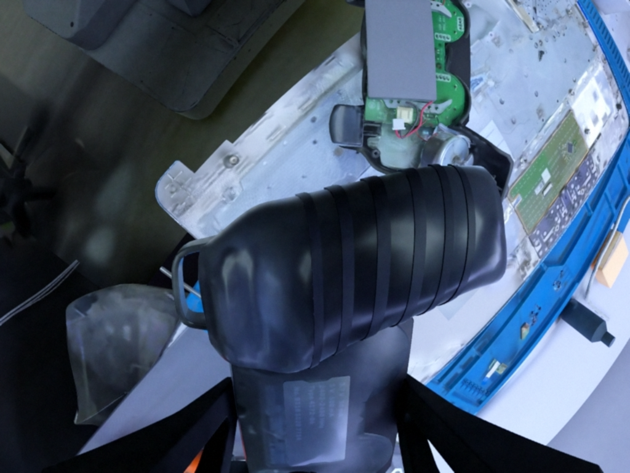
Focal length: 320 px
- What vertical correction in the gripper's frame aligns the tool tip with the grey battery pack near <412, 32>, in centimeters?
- 14.2 centimeters up
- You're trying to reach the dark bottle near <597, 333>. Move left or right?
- Right
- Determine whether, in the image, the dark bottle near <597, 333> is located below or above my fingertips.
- Above
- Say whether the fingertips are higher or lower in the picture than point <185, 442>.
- Higher
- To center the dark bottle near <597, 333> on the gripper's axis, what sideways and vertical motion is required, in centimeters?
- 27.2 centimeters right, 7.0 centimeters down
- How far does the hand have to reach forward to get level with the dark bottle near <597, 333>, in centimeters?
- 10.1 centimeters
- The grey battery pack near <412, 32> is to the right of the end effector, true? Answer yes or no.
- Yes
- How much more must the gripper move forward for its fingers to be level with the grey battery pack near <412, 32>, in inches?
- 2.9 inches
